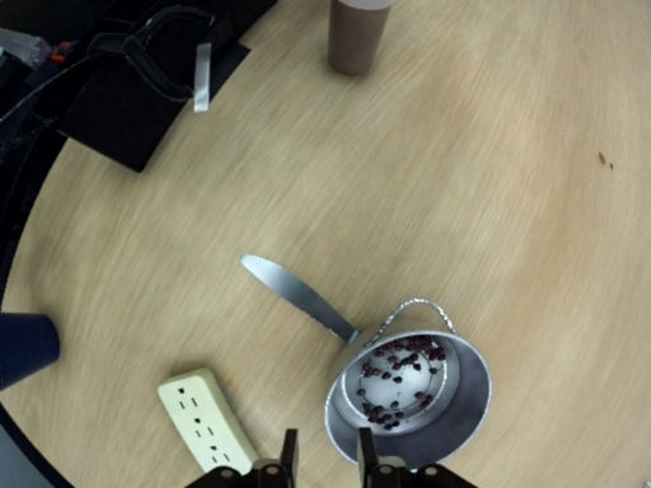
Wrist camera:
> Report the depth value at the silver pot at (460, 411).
Estimated at 19.6 cm.
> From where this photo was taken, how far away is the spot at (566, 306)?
It's roughly 24.1 cm from the lens.
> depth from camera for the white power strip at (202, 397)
Close to 19.8 cm.
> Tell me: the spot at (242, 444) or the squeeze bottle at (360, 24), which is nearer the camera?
Going with the squeeze bottle at (360, 24).
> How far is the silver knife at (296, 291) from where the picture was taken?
It's about 22.9 cm away.
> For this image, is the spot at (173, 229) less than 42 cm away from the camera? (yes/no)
yes
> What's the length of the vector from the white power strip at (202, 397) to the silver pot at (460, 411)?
Around 21.1 cm.
